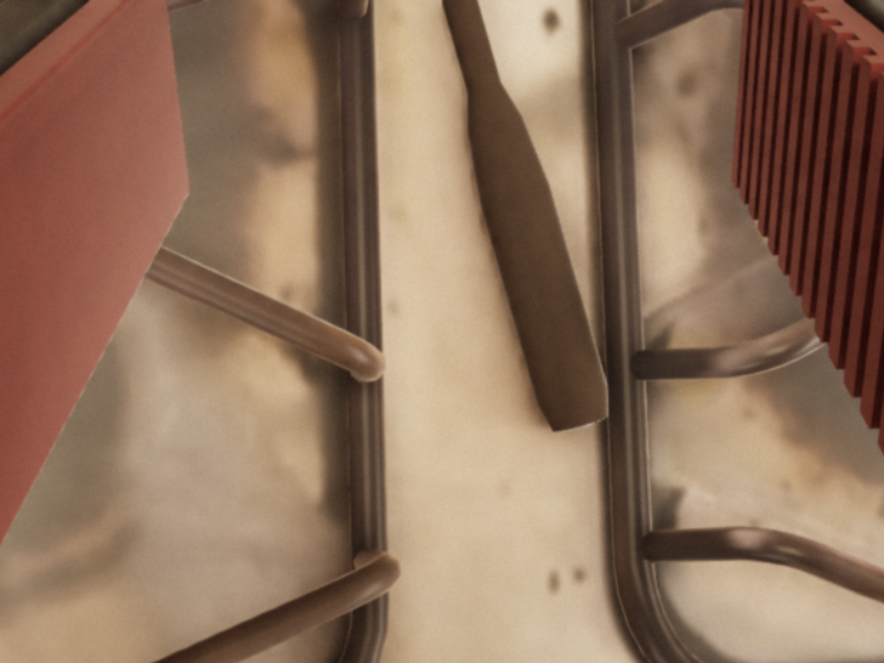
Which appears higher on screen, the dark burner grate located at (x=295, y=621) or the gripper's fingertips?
the gripper's fingertips
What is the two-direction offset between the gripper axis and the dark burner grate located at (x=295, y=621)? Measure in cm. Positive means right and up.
(-2.6, -10.2)
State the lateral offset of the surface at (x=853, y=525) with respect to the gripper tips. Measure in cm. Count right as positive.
9.1
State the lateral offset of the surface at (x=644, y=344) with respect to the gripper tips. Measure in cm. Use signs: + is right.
4.1
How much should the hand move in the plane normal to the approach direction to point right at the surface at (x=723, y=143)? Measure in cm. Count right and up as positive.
(6.1, -6.1)
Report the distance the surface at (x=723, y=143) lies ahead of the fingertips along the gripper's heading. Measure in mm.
169
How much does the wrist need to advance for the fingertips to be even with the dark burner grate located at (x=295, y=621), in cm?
4.9
